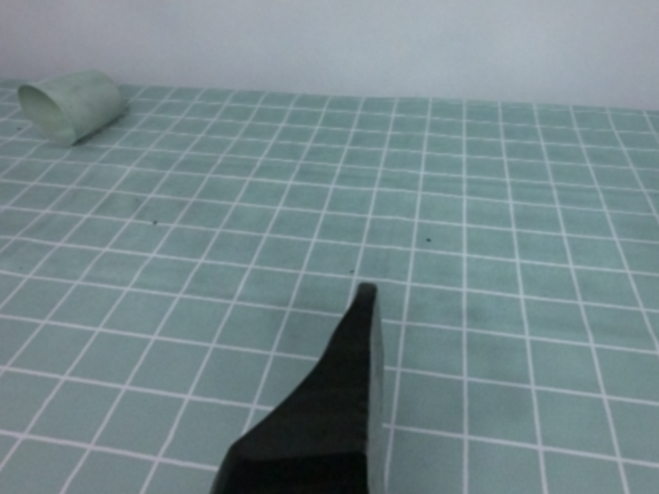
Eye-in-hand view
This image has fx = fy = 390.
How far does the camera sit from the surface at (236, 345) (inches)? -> Somewhere near 12.2 in.
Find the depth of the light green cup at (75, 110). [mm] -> Roughly 493 mm from the viewpoint.
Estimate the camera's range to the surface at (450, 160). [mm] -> 440 mm.
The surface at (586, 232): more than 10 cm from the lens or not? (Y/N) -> Y
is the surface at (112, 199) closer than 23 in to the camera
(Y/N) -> Y
